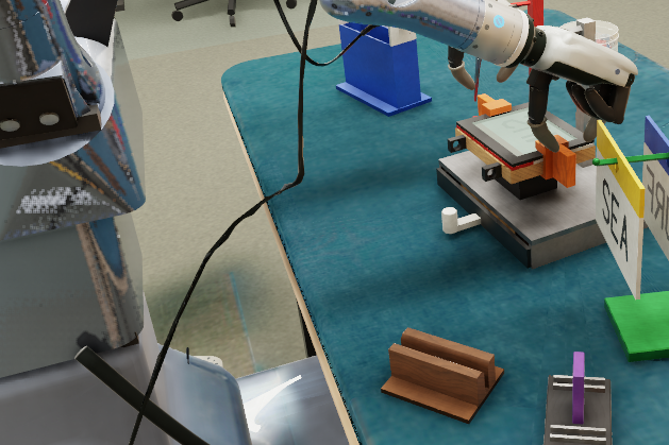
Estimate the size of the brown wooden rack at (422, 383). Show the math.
Physical size ≈ 9.6 cm
Edges: (389, 358), (491, 392)
Size in pixels = √((491 - 389)² + (392 - 358)²) = 108 px
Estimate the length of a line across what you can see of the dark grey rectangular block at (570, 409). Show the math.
Physical size ≈ 5.4 cm
Edges: (545, 409), (611, 409)
Size in pixels = 611 - 545 = 66 px
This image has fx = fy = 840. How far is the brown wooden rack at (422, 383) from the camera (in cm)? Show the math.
Distance = focal length × physical size / size in pixels = 840 × 9.6 / 108 = 74.7 cm
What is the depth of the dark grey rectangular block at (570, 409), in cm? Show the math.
Distance = focal length × physical size / size in pixels = 840 × 5.4 / 66 = 68.7 cm
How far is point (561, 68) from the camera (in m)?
0.797
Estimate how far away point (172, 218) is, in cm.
253.0
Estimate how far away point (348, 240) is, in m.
0.988
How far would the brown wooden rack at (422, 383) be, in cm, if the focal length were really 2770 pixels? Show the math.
Distance = focal length × physical size / size in pixels = 2770 × 9.6 / 108 = 246.2 cm
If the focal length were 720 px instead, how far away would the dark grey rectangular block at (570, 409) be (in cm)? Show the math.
Distance = focal length × physical size / size in pixels = 720 × 5.4 / 66 = 58.9 cm
